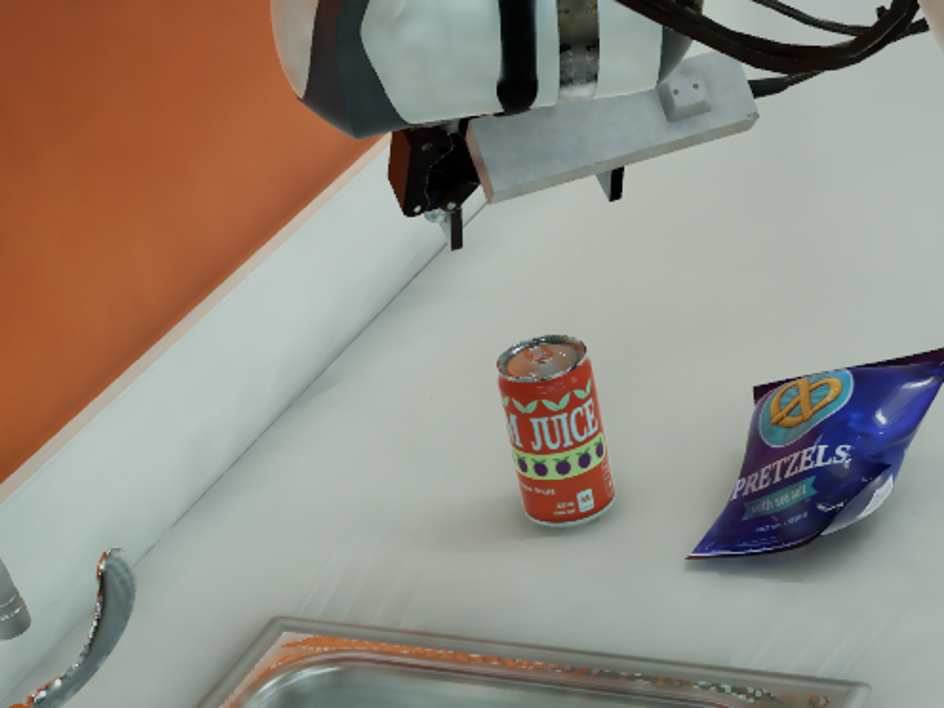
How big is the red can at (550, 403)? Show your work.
True span ~ 11.4 cm
Edges: (537, 337), (574, 525)
Span in pixels = sqrt((574 - 537)**2 + (525 - 337)**2) = 192 px
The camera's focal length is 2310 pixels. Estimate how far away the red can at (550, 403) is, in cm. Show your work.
Distance from the camera = focal length * true span / span in pixels = 2310 * 11.4 / 192 = 137.2 cm
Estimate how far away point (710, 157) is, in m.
1.813
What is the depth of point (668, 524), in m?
1.366
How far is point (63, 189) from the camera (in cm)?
138.6
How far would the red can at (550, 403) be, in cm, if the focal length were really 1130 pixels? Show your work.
Distance from the camera = focal length * true span / span in pixels = 1130 * 11.4 / 192 = 67.1 cm
